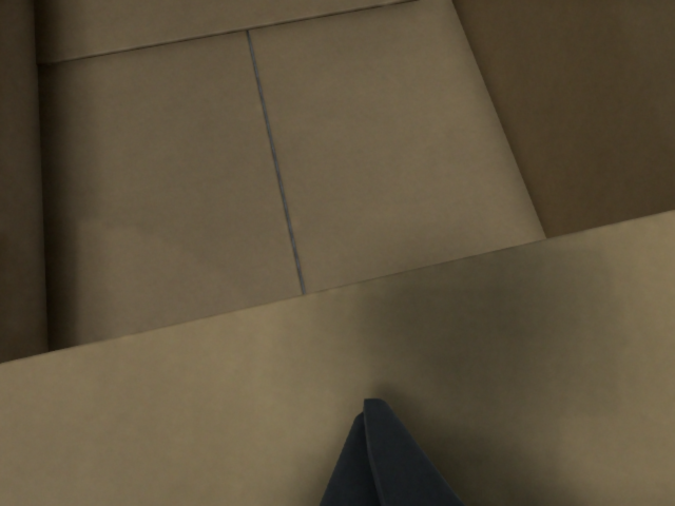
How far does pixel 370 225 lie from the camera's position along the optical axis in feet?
1.010

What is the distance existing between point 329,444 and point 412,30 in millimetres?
290

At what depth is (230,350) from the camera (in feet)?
0.393

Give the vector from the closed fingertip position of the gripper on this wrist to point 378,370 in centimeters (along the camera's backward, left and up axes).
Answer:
(-1.5, -0.2, 0.8)

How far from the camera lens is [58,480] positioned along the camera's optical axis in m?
0.110

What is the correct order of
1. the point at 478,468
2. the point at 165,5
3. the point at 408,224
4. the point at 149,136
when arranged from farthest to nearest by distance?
the point at 165,5, the point at 149,136, the point at 408,224, the point at 478,468

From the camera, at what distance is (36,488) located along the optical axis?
4.32 inches

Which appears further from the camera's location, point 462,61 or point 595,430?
point 462,61

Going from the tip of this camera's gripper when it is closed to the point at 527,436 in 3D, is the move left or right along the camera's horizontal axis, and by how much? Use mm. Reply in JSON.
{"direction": "right", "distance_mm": 26}

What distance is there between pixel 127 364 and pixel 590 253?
0.087 metres

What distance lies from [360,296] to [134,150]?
23.6cm

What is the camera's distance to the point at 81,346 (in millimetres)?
121

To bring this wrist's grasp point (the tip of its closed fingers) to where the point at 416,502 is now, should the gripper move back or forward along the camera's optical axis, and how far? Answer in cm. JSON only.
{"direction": "back", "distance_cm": 3.8}

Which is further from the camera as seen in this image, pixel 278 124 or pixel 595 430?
pixel 278 124

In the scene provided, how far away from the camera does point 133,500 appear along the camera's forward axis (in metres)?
0.108

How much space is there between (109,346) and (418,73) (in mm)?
262

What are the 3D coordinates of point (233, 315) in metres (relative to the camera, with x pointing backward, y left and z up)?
(-0.123, 0.019, -0.011)

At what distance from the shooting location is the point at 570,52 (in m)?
0.244

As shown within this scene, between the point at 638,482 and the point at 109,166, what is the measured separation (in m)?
0.280

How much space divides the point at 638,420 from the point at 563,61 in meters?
0.174

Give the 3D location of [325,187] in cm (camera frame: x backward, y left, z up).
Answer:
(-31.7, 0.6, 3.1)

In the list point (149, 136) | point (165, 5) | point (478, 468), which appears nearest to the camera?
point (478, 468)

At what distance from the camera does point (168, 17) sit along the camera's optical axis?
361mm

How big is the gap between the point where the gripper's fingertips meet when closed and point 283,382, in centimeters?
2.1

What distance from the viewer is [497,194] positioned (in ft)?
1.027

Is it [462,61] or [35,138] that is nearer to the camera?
[35,138]

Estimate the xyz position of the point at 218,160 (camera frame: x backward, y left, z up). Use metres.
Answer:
(-0.325, 0.057, 0.044)
